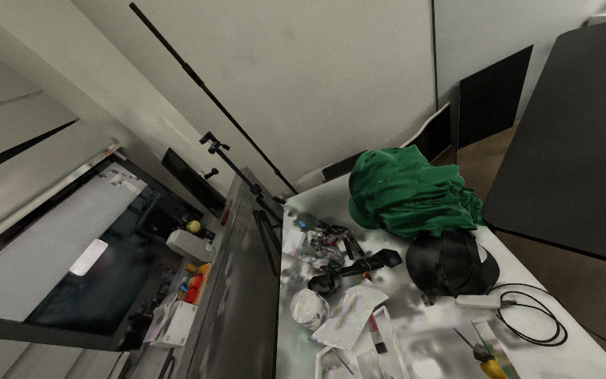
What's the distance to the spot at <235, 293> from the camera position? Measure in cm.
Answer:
About 111.0 centimetres.
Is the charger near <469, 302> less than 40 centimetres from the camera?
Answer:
No.
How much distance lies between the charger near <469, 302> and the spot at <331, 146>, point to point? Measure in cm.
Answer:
About 136.3 centimetres.
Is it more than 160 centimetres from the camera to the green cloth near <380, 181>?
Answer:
No.
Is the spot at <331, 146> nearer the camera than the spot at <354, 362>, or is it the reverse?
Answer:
The spot at <354, 362>.
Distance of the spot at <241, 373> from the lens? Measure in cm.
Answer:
About 96.0 centimetres.
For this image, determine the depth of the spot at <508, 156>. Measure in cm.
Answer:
About 69.7 centimetres.
